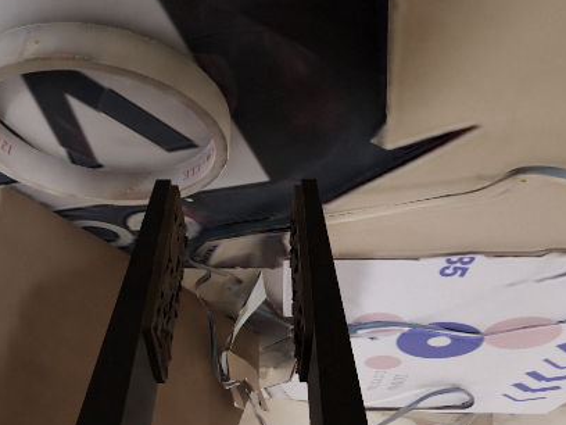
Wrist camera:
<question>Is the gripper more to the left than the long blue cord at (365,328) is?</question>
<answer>yep</answer>
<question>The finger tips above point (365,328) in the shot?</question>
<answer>yep</answer>
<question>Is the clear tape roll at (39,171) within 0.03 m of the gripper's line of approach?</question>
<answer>nope</answer>
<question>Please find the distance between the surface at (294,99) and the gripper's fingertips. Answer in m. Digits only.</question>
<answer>0.044</answer>
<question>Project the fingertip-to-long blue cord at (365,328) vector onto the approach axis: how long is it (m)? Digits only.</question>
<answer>0.073</answer>
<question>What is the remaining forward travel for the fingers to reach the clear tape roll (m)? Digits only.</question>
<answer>0.038</answer>
